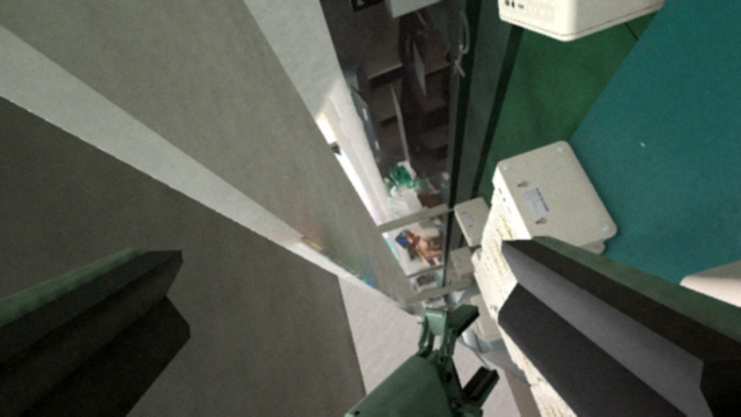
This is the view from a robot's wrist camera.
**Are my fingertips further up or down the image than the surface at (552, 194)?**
Down

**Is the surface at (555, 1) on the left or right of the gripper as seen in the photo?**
Right

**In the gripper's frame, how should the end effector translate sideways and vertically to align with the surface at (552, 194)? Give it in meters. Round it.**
Right by 0.26m; down by 0.03m

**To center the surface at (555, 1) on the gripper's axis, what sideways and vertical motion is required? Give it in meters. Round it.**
Right by 0.17m; up by 0.15m

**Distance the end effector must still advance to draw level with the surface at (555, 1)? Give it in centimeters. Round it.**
22cm

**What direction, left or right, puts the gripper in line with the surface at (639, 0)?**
Right

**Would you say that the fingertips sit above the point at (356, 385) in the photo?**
Yes

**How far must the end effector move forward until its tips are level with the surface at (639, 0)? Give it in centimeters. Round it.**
21cm

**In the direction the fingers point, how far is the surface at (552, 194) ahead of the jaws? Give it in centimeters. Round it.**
35cm

